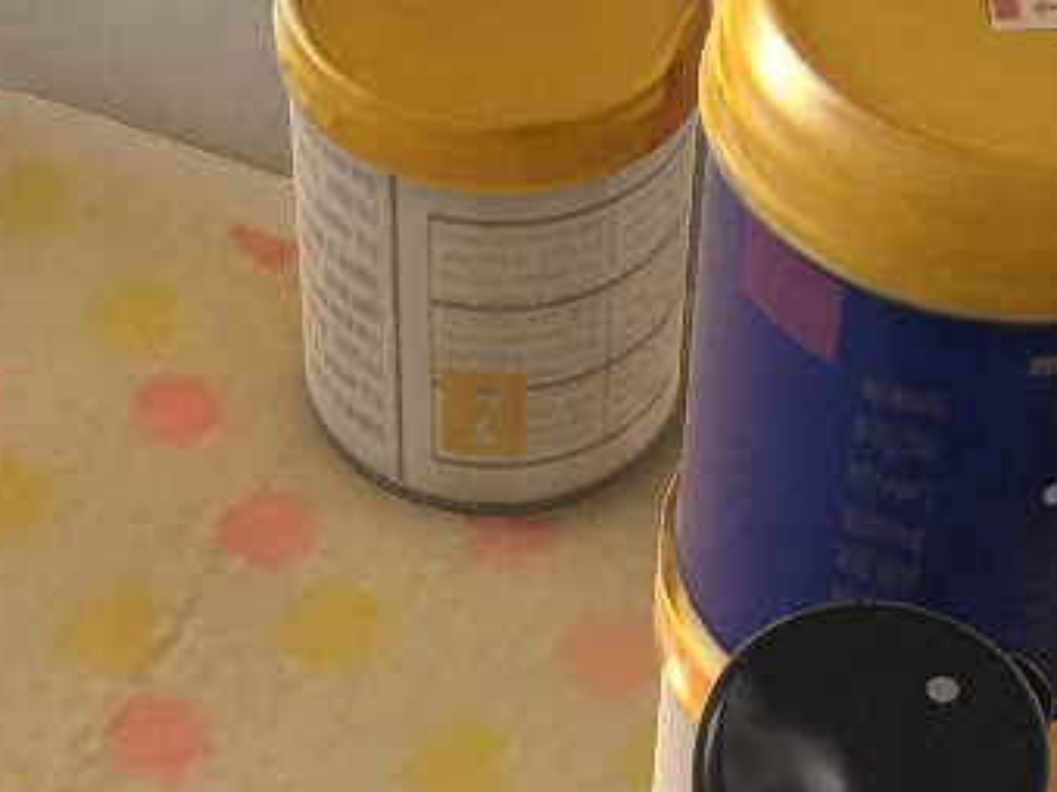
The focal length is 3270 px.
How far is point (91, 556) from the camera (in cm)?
106.3
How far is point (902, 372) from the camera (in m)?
0.694
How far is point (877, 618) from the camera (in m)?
0.656
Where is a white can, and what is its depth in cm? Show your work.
Pixel: (553, 325)
Edge pixels: (303, 305), (682, 313)
Span in the image = √((682 - 303)² + (313 - 305)²) = 379 px
Physical span ≈ 12.2 cm
Depth = focal length × physical span / span in the image = 3270 × 12.2 / 379 = 105.3 cm
